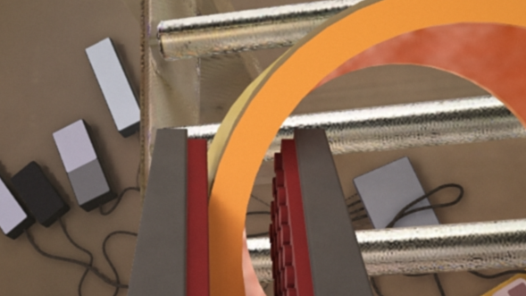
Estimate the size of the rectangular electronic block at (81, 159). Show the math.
Physical size ≈ 12.1 cm
Edges: (68, 125), (99, 204)
Size in the image = √((99 − 68)² + (204 − 125)²) = 85 px
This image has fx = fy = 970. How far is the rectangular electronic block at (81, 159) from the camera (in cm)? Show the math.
Depth = focal length × physical size / size in the image = 970 × 12.1 / 85 = 138.1 cm
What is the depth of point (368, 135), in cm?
53.1
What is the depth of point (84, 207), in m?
1.29
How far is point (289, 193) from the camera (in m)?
0.14
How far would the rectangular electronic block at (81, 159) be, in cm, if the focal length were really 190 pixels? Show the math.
Depth = focal length × physical size / size in the image = 190 × 12.1 / 85 = 27.0 cm
